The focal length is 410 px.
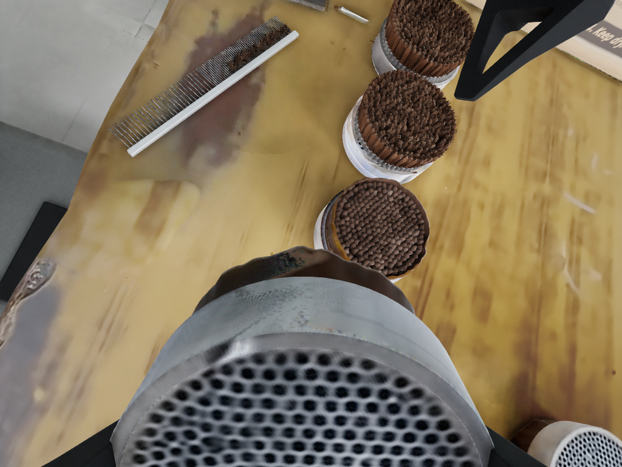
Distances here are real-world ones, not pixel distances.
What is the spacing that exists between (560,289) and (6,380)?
0.45 meters

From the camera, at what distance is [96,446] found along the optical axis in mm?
80

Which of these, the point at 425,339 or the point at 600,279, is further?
the point at 600,279

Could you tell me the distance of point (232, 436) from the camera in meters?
0.08

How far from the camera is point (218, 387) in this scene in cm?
7.8

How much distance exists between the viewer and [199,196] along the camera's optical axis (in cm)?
32.2

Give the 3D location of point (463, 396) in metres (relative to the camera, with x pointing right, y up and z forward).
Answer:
(0.029, -0.031, 0.078)

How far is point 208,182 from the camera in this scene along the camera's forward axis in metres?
0.33

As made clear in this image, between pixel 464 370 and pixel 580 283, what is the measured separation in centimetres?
15.7

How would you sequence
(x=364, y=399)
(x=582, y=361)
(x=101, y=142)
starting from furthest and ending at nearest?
(x=582, y=361), (x=101, y=142), (x=364, y=399)

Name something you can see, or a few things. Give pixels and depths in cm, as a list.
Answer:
- silver metal comb [187,112]: 33.2 cm

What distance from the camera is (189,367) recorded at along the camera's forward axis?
0.250 feet

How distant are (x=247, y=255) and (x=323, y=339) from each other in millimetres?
252

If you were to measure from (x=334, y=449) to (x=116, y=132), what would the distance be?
309mm

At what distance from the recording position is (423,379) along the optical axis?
76 mm

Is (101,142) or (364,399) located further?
(101,142)

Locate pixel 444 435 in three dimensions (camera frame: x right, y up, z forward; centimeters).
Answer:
(2.6, -4.0, 8.1)

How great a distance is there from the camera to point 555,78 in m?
0.46
